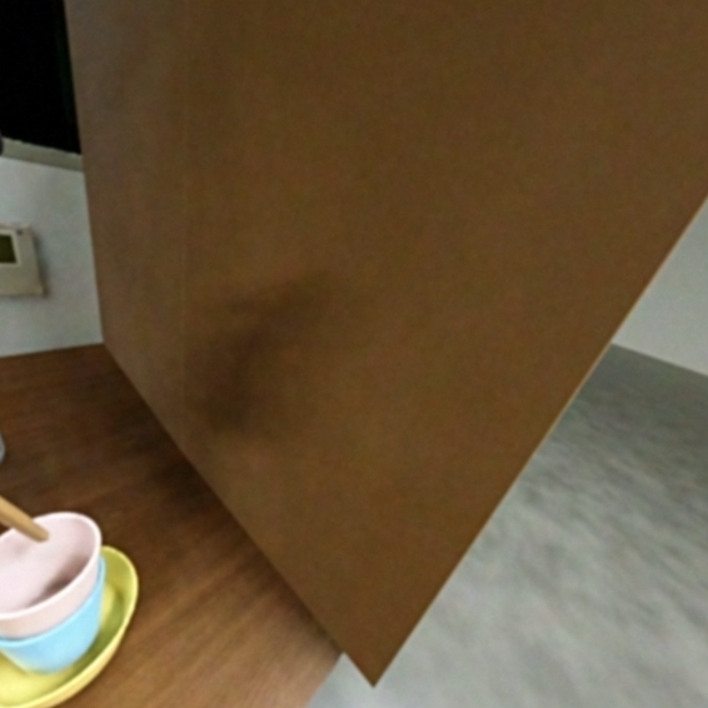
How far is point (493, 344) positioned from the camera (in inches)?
7.19

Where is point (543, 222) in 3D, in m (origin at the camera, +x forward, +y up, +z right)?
(0.161, 0.061, 0.087)

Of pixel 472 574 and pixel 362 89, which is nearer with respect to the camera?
pixel 362 89

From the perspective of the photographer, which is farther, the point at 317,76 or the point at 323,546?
the point at 323,546

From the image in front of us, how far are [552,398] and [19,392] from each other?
0.774 meters

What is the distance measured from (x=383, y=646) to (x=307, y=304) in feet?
1.033

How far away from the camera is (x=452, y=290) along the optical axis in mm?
190

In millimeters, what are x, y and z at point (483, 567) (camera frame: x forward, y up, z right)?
(1299, -870, 510)

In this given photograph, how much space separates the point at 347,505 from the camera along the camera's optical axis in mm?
275

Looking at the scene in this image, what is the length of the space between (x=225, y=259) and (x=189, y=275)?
84 mm

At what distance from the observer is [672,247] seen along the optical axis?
139mm

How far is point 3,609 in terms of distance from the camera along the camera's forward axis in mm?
215

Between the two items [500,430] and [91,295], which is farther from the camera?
[91,295]

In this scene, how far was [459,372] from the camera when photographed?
0.643 feet

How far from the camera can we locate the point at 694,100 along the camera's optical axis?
0.426ft

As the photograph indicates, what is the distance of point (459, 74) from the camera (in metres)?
0.170

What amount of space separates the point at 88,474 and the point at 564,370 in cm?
56.4
